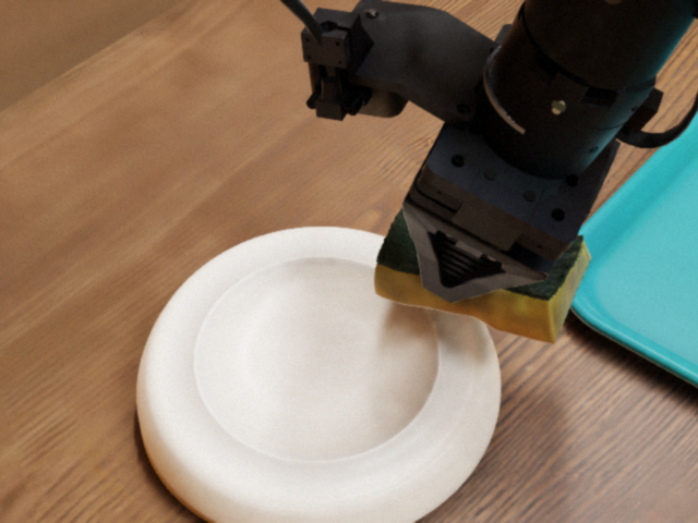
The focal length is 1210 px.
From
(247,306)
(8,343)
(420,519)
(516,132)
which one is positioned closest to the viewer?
(516,132)

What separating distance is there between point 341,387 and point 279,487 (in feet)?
0.20

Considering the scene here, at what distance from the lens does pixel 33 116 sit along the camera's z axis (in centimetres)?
80.1

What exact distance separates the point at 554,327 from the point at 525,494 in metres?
0.09

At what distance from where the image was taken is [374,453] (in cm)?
56.5

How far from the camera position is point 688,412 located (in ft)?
1.98

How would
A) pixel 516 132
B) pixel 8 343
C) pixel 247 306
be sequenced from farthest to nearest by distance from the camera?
pixel 8 343
pixel 247 306
pixel 516 132

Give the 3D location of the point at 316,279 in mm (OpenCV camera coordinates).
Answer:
(-17, 9, 627)

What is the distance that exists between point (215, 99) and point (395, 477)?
0.34 metres

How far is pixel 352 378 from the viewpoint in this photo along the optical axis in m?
0.59

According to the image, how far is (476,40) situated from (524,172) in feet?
0.22

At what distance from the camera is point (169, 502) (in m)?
0.59

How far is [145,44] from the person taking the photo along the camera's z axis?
33.31 inches

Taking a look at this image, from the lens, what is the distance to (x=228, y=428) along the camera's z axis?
1.883 ft

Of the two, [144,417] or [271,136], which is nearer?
[144,417]

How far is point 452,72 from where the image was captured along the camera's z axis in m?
0.49

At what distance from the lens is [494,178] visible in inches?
18.61

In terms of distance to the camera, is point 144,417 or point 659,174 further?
point 659,174

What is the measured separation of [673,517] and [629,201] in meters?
0.20

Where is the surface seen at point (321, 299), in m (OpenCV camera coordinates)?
(-0.014, 0.019, 0.620)

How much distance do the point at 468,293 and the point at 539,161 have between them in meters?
0.09

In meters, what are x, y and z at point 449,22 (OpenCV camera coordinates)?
(0.042, -0.100, 0.509)

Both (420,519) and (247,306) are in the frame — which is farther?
(247,306)
